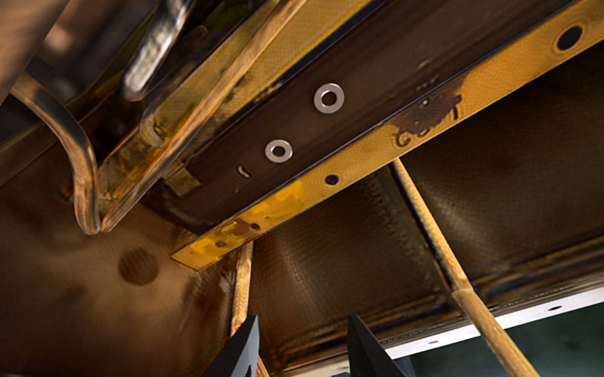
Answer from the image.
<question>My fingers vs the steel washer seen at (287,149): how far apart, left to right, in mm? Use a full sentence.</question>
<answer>The lateral move that lines the hand up with the steel washer seen at (287,149) is 13mm left.</answer>
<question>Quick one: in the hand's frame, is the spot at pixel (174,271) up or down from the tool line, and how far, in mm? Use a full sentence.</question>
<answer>The up/down offset of the spot at pixel (174,271) from the tool axis, in the gripper's own frame, is 132mm down.</answer>
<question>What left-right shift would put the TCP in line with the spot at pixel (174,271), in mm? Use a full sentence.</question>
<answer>With respect to the gripper tips, the lateral displacement of the spot at pixel (174,271) is 162mm left.</answer>
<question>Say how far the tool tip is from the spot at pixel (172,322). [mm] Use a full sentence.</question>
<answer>From the end effector fingertips to the spot at pixel (172,322) it is 268mm.</answer>
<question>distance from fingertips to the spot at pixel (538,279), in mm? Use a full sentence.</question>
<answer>The straight-line distance between the gripper tips and the spot at pixel (538,279) is 192mm.</answer>
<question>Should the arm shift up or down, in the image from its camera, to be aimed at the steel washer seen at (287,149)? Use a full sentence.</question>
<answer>To point right at the steel washer seen at (287,149), the image-frame shift for the gripper is up.</answer>
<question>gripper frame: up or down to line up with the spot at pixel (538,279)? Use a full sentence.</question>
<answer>In the gripper frame, pointing straight at the spot at pixel (538,279) requires the gripper to move down.</answer>
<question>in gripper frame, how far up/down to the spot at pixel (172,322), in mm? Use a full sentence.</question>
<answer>The TCP, moving up or down in the tool frame to center on the spot at pixel (172,322), needs to go 165mm down.</answer>
